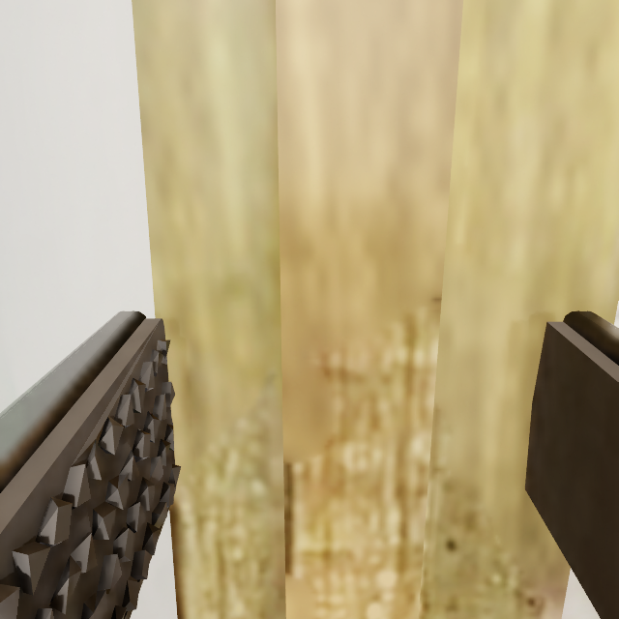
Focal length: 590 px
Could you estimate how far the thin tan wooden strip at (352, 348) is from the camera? 8.2 cm
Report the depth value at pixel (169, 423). 7.5 cm
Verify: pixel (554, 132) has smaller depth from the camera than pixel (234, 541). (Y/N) Y
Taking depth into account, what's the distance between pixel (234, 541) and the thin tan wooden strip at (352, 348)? 4.0 cm
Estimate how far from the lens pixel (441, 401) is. 8.8 cm
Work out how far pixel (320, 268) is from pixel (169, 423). 2.8 cm
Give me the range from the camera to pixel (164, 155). 7.7 cm
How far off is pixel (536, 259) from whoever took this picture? 8.2 cm
